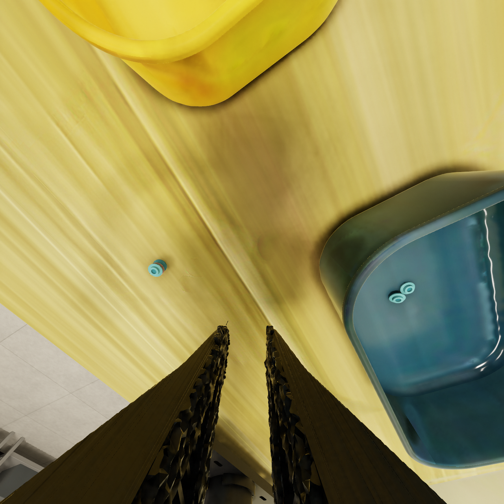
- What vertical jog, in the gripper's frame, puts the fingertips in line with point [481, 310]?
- The TCP, moving up or down in the gripper frame to center on point [481, 310], needs to go 30 mm down.
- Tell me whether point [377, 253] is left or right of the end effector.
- Right, no doubt.
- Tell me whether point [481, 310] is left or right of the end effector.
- Right, no doubt.
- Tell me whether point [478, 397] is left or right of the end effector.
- Right, no doubt.
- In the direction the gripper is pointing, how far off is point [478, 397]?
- 47 mm ahead.
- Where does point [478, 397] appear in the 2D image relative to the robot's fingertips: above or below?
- In the 2D image, point [478, 397] is below the robot's fingertips.
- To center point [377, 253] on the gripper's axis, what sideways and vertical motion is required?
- The gripper should go 60 mm to the right and 43 mm up.
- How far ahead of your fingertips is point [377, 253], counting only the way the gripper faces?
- Approximately 7 mm.
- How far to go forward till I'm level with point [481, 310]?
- Approximately 65 mm.
